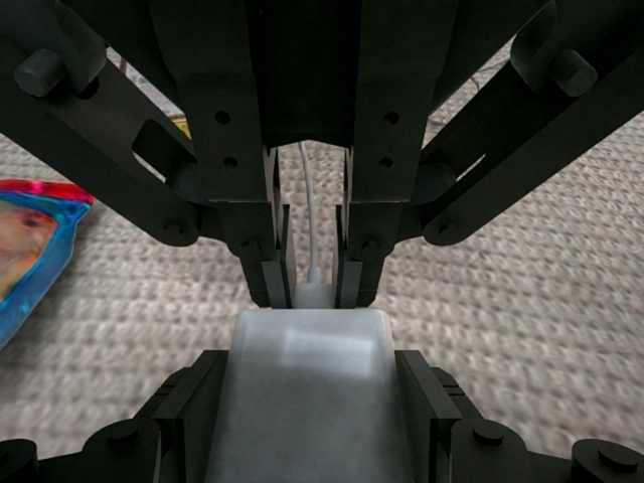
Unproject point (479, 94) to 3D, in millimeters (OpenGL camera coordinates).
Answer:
(37, 35, -87)

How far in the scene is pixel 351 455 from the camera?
0.280 feet

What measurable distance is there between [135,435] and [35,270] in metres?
0.114

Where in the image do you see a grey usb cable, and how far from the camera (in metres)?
(313, 262), 0.142 metres

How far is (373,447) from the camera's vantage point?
86mm

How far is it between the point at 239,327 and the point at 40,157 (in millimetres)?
64

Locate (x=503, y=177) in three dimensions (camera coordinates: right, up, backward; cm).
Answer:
(3.8, 1.3, -7.7)

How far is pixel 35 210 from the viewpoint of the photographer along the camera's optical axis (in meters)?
0.171

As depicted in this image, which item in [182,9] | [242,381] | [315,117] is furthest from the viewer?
[242,381]

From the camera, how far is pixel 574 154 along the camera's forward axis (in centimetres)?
7.2

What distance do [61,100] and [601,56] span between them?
95 mm

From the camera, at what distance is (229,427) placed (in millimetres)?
89

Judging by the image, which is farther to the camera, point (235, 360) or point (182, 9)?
point (235, 360)

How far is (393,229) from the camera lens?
89 millimetres

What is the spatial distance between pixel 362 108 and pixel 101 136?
5.1 cm

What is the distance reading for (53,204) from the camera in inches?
7.14

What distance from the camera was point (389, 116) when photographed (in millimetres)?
63

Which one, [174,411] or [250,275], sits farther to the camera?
[250,275]
